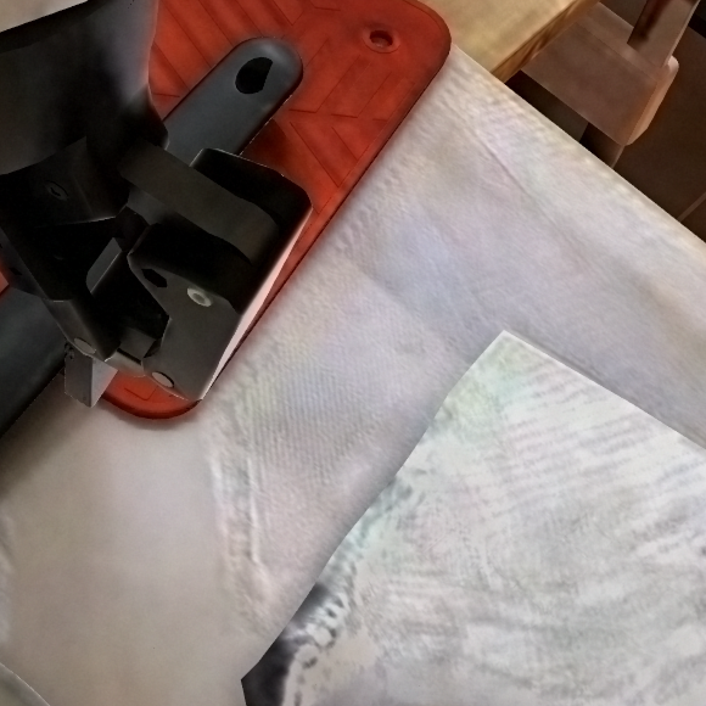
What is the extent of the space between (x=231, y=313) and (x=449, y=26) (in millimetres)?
394

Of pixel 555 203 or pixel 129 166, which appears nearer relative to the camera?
pixel 129 166

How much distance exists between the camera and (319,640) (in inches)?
18.91

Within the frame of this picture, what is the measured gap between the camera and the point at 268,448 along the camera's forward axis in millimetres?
538

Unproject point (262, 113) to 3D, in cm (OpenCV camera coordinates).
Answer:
(-2.7, -7.1, 57.0)

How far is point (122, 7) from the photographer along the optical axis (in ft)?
0.974

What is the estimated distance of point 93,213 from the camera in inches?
13.50

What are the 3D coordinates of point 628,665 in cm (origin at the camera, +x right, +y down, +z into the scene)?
(7.4, 8.3, 52.1)

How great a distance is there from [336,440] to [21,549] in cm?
9.4

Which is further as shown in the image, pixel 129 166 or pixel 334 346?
pixel 334 346

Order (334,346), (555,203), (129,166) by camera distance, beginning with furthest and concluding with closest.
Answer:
1. (555,203)
2. (334,346)
3. (129,166)

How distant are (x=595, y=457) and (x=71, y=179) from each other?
0.258m

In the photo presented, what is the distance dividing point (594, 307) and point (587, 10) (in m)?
0.209

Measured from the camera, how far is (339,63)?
0.615 metres

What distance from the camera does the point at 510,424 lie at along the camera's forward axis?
1.828 feet

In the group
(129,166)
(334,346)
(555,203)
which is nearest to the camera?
(129,166)

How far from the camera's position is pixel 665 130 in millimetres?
1900

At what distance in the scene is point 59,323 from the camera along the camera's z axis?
39.1cm

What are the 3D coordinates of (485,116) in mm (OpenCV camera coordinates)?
(43, -77, 623)

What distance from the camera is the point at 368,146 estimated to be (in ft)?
1.968

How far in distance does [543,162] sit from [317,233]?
0.283 ft

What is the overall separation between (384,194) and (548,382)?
8.0cm
